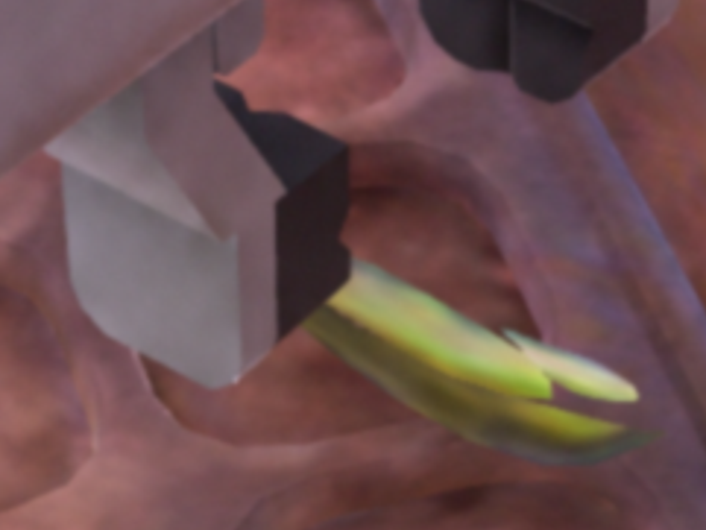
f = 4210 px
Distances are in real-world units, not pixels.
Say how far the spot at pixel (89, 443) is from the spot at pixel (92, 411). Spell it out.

three millimetres

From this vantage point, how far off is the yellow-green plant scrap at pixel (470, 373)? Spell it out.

three hundred seventy millimetres

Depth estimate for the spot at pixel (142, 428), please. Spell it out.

three hundred seventy-one millimetres

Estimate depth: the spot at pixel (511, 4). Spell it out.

three hundred sixty-one millimetres

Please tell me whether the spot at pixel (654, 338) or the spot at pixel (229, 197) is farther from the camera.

the spot at pixel (654, 338)

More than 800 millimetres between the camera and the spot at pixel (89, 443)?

no

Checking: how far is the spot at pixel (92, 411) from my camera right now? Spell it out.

three hundred seventy-seven millimetres

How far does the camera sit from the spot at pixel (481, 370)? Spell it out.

three hundred seventy millimetres

